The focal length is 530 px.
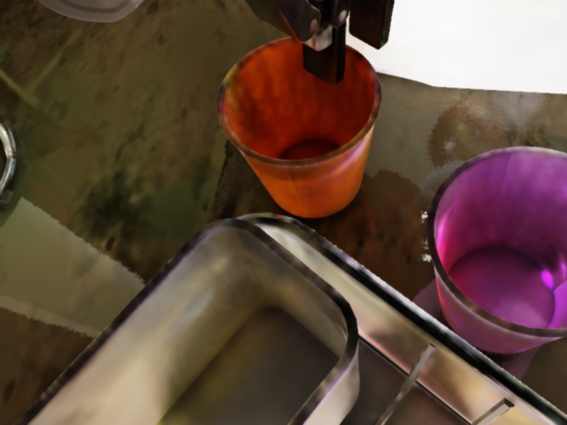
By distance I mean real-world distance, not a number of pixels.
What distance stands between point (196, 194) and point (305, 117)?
0.085m

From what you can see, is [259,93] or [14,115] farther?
[14,115]

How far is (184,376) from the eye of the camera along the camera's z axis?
0.229m

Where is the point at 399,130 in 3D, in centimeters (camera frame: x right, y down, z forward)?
(7.5, -5.3, 34.3)

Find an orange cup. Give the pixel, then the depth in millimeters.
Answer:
[277, 102], 311 millimeters

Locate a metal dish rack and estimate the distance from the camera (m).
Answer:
(155, 319), 0.179 m

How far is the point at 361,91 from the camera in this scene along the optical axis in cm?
28.1

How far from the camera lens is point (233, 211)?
1.093 feet

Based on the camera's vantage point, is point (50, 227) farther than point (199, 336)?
Yes

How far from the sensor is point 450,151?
0.331m

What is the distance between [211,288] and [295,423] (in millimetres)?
72

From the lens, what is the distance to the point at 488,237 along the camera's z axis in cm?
28.7

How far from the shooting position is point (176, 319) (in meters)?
0.192

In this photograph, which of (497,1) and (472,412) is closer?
(472,412)

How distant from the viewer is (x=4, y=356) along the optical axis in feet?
1.022

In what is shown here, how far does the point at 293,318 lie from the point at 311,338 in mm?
13

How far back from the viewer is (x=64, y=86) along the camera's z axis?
1.320 ft

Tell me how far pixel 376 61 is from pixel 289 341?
0.209 m

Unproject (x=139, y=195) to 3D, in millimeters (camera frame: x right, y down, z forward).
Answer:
(-94, -11, 349)
